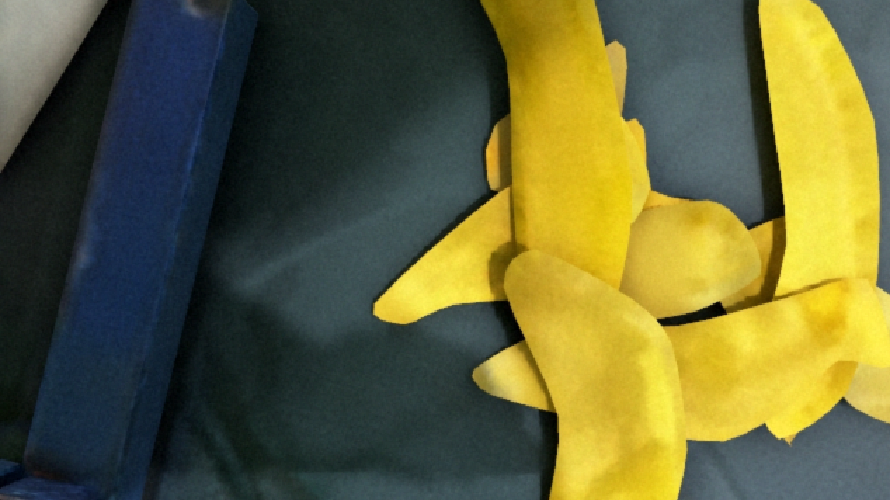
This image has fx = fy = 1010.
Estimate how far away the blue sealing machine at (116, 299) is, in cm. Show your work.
Actual size ≈ 3.2 cm
Edges: (64, 287), (185, 316)
Size in the image = √((185 − 64)² + (316 − 287)²) = 124 px
Distance = focal length × actual size / size in the image = 1010 × 3.2 / 124 = 26.1 cm
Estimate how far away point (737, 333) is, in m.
0.275
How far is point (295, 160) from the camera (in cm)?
28.7
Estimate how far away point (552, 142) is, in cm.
26.9
